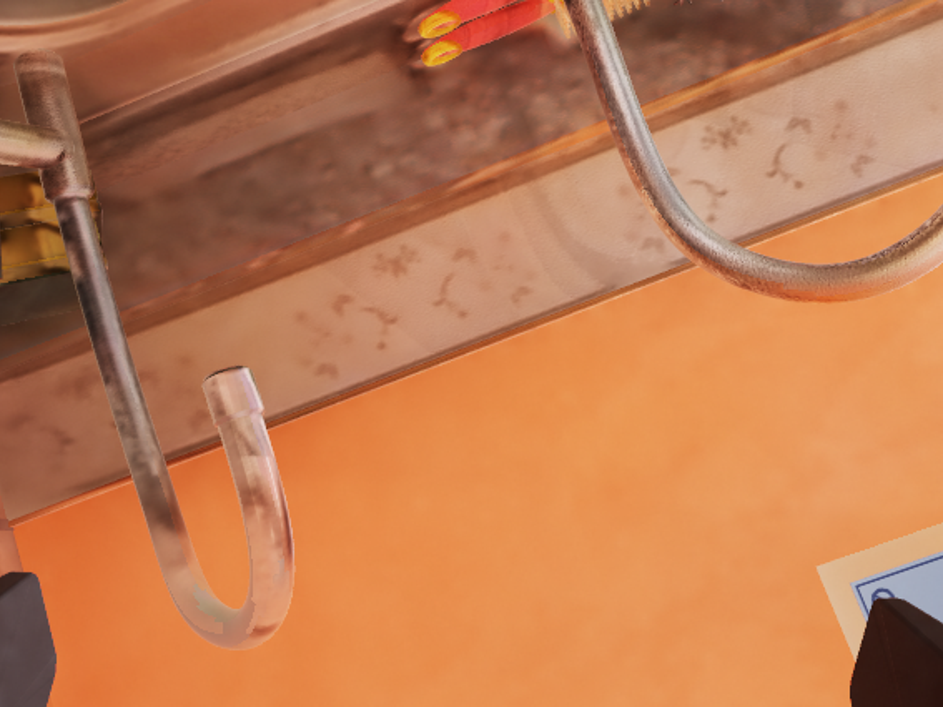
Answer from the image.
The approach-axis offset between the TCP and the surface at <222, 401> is 27.7 cm.
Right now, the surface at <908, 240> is 40.2 cm from the gripper tips.
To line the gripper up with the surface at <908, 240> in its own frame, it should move 18.8 cm right and 8.9 cm down.
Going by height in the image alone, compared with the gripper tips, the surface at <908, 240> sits higher.
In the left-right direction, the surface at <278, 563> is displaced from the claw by 7.4 cm left.
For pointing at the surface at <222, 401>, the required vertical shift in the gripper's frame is down.
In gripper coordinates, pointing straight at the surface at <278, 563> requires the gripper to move down.
